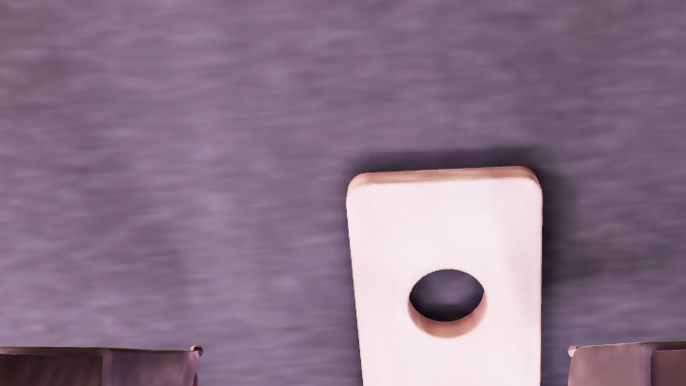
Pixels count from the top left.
[request] Okay, the spot at pixel column 438, row 294 versus the spot at pixel column 105, row 363: which one's closer to the camera? Reply in plain English.
[reply] The spot at pixel column 105, row 363 is the nearer one.
[request] how far the spot at pixel column 105, row 363 from the spot at pixel column 561, row 334
I need it in cm. Reply in plain English.
[reply] The distance is about 7.5 centimeters.
[request] From this vantage point, how far off is the spot at pixel column 603, row 64? I need it in cm. Reply in plain English.
[reply] 11.5 centimeters, roughly.
[request] Need the closer of the spot at pixel column 503, row 122 and the spot at pixel column 675, row 346 to the camera. Reply in plain English.
[reply] The spot at pixel column 675, row 346 is the nearer one.
